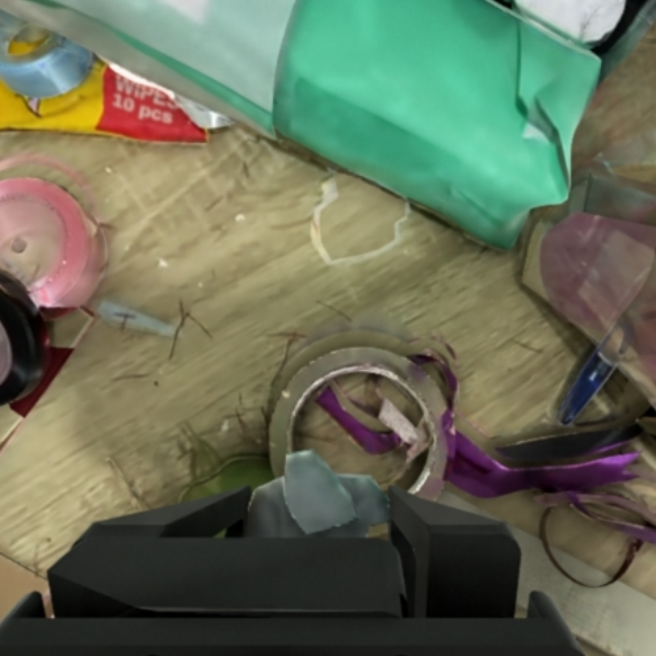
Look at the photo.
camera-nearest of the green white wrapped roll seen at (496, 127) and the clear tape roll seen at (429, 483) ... green white wrapped roll
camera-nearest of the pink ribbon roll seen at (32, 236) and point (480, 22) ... point (480, 22)
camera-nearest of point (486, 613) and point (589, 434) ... point (486, 613)
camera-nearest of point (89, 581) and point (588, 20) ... point (89, 581)
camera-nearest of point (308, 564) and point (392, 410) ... point (308, 564)
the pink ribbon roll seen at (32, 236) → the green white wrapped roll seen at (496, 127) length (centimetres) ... 23.4
